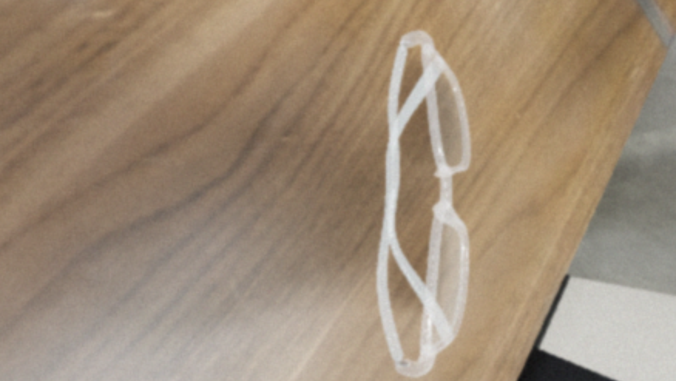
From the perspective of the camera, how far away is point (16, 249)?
0.14 meters

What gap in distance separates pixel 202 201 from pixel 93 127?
4.2 centimetres

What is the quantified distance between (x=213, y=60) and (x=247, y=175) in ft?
0.15

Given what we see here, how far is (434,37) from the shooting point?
19.2 centimetres

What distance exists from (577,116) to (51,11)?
258 millimetres

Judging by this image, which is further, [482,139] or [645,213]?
[645,213]

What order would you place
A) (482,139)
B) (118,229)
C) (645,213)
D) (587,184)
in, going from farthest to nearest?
1. (645,213)
2. (587,184)
3. (482,139)
4. (118,229)

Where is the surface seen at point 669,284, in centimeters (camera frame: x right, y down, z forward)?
(87.4, 24.7, 90.6)

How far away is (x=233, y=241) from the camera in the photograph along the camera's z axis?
0.16m

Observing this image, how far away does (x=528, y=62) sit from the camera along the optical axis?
0.21m

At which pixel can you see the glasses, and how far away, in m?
[446, 222], 0.152 m

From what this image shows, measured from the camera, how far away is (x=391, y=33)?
184 mm

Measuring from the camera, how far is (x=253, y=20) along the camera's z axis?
0.17 m

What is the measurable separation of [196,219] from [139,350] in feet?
0.15

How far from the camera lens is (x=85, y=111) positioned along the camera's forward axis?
14.8 cm

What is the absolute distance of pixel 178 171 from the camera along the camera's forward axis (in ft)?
0.51

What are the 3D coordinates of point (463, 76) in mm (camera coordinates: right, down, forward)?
(69, -62, 197)

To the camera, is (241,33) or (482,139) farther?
(482,139)
